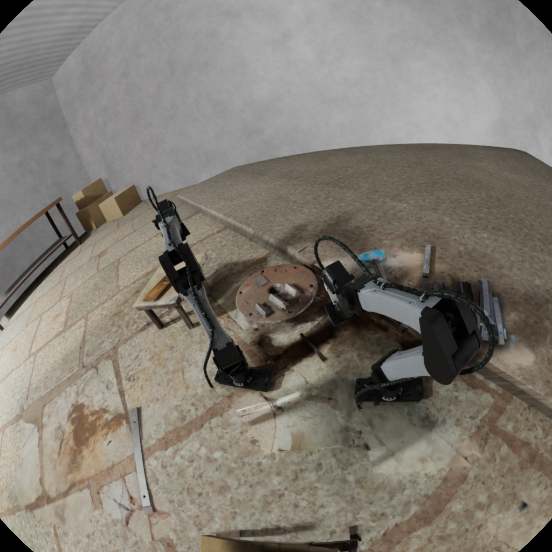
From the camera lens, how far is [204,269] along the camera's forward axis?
140.3 centimetres

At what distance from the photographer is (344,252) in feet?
3.360

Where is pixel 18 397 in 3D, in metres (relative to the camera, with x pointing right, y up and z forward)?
(-1.689, -0.796, 0.891)

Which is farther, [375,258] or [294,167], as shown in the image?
[294,167]

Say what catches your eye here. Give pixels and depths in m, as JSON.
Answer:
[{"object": "low four-legged stand", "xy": [168, 299], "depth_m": 0.940}]

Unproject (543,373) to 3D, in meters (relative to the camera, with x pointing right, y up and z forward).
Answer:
(0.737, -0.268, 0.375)

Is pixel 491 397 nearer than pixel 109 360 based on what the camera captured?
Yes

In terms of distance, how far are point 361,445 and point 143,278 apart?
1.559m

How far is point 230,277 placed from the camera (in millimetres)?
1272

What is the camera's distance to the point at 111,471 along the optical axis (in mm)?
564

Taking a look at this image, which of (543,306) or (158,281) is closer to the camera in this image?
(543,306)

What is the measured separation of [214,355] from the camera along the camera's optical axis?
27.31 inches

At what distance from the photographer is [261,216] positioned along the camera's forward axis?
150.7 cm

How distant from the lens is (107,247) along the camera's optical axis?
2.368 meters

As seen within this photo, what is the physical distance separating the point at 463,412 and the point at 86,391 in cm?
147.5

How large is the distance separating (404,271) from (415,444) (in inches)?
23.05

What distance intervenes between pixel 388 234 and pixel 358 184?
0.668m

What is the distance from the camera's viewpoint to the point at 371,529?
1.140 ft
